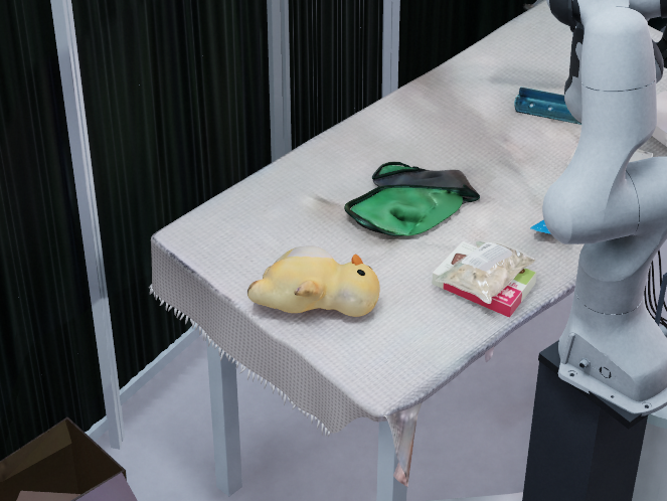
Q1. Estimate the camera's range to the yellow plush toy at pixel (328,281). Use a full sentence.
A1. The yellow plush toy at pixel (328,281) sits 9.2 feet from the camera.

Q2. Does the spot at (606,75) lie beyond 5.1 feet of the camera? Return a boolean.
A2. true

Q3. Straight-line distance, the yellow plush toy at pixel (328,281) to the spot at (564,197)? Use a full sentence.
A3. The estimated distance from the spot at (564,197) to the yellow plush toy at pixel (328,281) is 1.6 feet.

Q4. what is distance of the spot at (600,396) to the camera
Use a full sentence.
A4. The camera is separated from the spot at (600,396) by 8.9 feet.

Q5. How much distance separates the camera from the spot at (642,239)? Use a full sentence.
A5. The spot at (642,239) has a depth from the camera of 8.4 feet.

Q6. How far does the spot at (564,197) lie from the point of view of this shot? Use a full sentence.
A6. The spot at (564,197) appears at a camera distance of 8.2 feet.

